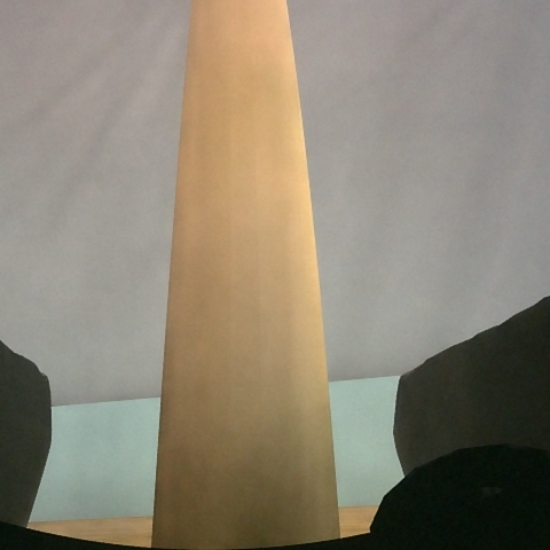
| Hand cam up/down from the gripper axis for the wide wooden hanger | Up. |
| pixel (250,67) depth (from camera) | 10.2 cm. |
| wrist frame vert delta from the tool axis to pixel (265,56) | 4.0 cm up. |
| tool tip to the wide wooden hanger along axis | 0.8 cm. |
| pixel (189,124) relative to gripper | 0.5 cm to the left, then 3.3 cm up, then 0.7 cm forward. |
| forward gripper travel left to pixel (265,56) | 1.5 cm. |
| sideways and up-down end effector shift to pixel (250,67) | 0.4 cm to the right, then 3.9 cm up. |
